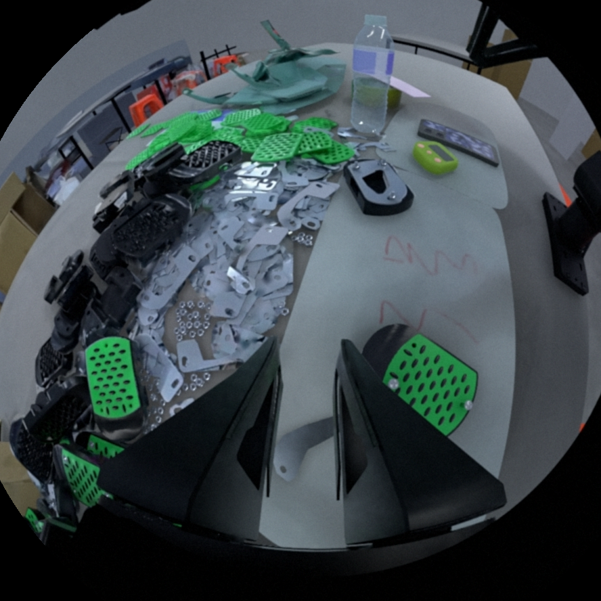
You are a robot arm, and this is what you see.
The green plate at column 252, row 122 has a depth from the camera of 38.0cm.
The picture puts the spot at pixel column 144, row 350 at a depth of 22.4cm.
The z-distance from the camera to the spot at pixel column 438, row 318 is 21.0cm.
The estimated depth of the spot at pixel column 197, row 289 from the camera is 25.0cm.
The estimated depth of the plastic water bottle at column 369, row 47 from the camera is 20.4cm.
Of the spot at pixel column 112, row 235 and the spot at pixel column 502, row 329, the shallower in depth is the spot at pixel column 502, row 329.
